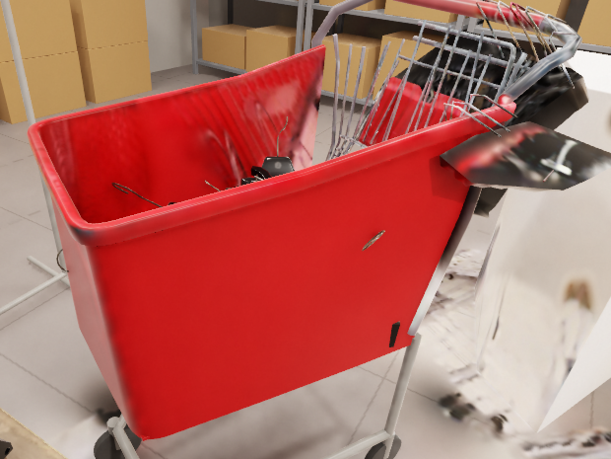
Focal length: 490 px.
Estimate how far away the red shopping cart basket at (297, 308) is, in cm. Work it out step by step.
True span ≈ 88.7 cm
Edges: (87, 344), (589, 144)
Span in the image = √((589 − 87)² + (344 − 144)²) = 540 px
Distance from the camera = focal length × true span ÷ span in the image = 490 × 88.7 ÷ 540 = 80.5 cm
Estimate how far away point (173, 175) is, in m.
1.020
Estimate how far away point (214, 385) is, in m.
0.805
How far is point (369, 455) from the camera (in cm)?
124.3
